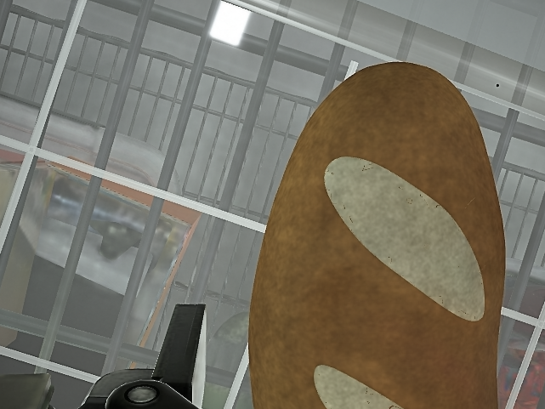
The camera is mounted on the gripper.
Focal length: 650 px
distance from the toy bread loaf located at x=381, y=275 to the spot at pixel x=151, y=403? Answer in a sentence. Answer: In the real scene, the toy bread loaf located at x=381, y=275 and the spot at pixel x=151, y=403 are separated by 0.060 m, point to point.
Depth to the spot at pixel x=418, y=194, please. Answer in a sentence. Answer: The z-distance from the camera to the spot at pixel x=418, y=194 is 0.145 m.
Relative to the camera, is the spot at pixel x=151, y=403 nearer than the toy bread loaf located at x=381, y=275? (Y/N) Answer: Y
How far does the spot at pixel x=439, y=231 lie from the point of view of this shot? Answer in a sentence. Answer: The spot at pixel x=439, y=231 has a depth from the camera of 0.145 m.
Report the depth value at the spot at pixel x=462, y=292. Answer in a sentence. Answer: The picture puts the spot at pixel x=462, y=292 at a depth of 0.148 m.
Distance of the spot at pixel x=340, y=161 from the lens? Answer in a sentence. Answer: In this image, the depth of the spot at pixel x=340, y=161 is roughly 0.149 m.
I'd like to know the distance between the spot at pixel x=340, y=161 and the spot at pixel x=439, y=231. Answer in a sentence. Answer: A string stretched from the spot at pixel x=340, y=161 to the spot at pixel x=439, y=231 would measure 0.027 m.
